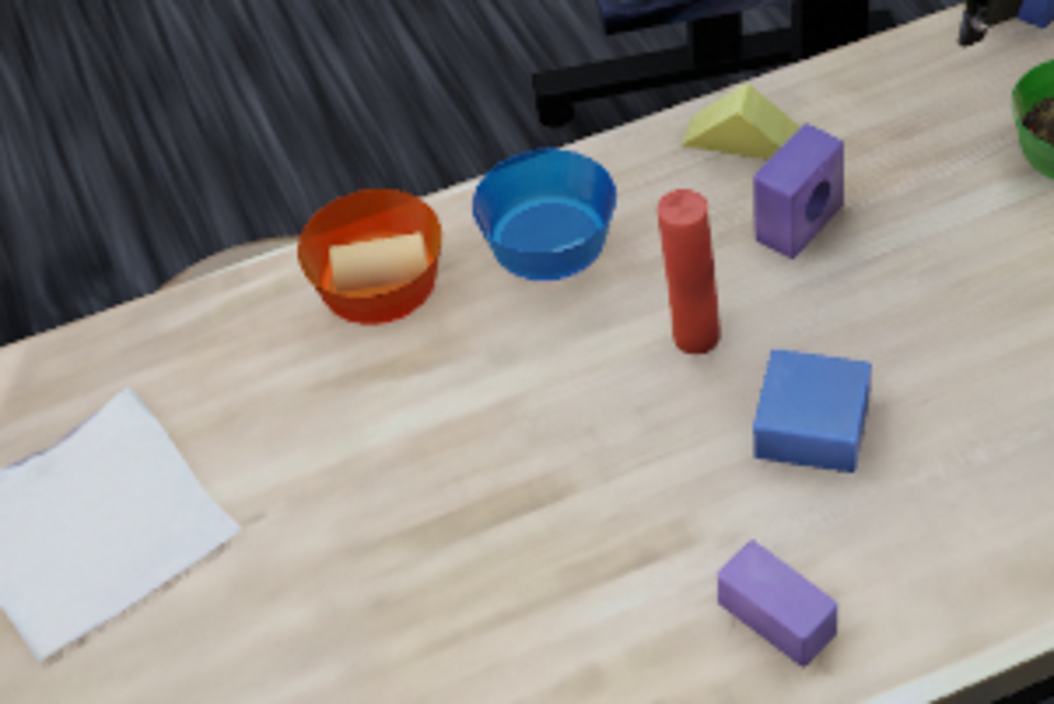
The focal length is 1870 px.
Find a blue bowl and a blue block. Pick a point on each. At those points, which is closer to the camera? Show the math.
Blue bowl: at (519, 197), depth: about 159.1 cm
Blue block: at (817, 390), depth: about 137.5 cm
Depths: 137.5 < 159.1
Closer to the camera: blue block
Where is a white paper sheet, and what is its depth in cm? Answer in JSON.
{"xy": [117, 544], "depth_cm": 139.0}
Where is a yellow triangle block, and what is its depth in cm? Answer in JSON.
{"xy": [758, 124], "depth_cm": 158.1}
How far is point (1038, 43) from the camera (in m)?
1.67
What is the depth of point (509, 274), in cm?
154.3
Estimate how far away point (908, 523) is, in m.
1.33
